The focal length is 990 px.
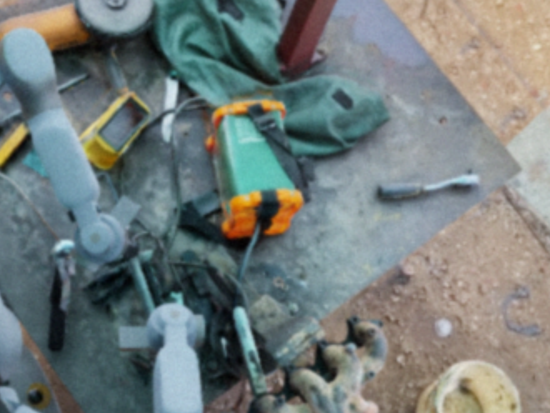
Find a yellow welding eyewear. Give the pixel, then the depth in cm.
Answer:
[110,125], 218.9 cm

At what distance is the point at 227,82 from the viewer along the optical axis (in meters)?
2.301

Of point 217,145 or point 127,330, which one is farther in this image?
point 217,145

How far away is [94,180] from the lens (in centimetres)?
180.5

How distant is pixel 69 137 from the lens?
5.842 feet

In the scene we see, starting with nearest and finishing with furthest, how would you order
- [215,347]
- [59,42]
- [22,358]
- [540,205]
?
[215,347], [59,42], [22,358], [540,205]

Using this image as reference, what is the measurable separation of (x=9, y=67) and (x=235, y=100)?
578mm

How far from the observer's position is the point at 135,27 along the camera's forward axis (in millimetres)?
2248

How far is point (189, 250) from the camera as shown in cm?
218.1

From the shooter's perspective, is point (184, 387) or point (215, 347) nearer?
point (184, 387)

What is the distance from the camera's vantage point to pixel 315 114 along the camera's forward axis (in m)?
2.301

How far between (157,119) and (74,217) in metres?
0.523

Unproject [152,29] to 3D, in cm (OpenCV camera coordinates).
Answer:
(-28.7, -41.4, 233.1)

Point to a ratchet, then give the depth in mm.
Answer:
(400,187), 2325 mm

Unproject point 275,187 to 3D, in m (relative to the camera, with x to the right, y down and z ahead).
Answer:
(0.001, -0.040, 2.076)

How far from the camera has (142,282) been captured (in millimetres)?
2118

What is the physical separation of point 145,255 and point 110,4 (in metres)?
0.578

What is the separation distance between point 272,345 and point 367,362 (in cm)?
18.7

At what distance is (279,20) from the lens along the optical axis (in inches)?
90.94
